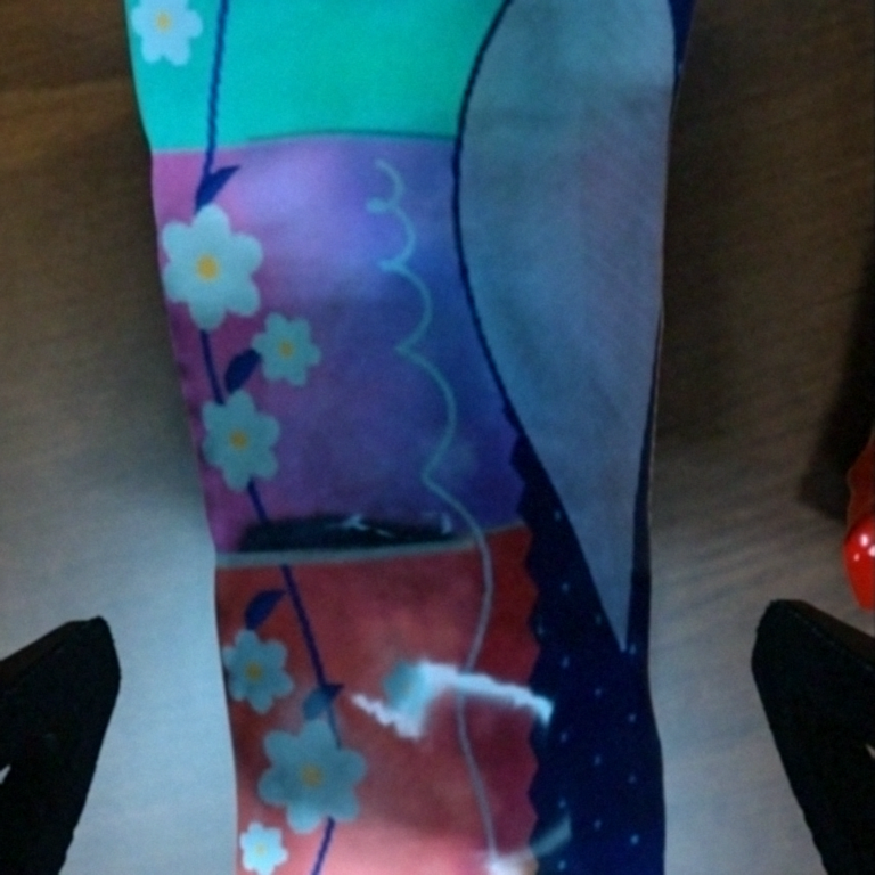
<question>Gripper aimed at pixel (552, 52), within 3.4 centimeters? (yes/no)</question>
<answer>no</answer>
<question>Gripper aimed at pixel (187, 262), within 3 centimeters? (yes/no)</question>
<answer>no</answer>
<question>How far does the hand have to reach forward to get level with pixel (552, 52) (centimetres)? Leave out the unit.</question>
<answer>1.6</answer>
<question>To reach pixel (150, 41), how far do I go left or right, up or down, forward or back (centimetres)?</question>
<answer>left: 3.6 / up: 8.1 / forward: 2.3</answer>
<question>How much more forward travel do the fingers need to be level with pixel (187, 262) (centimetres)? Leave out the unit.</question>
<answer>1.2</answer>
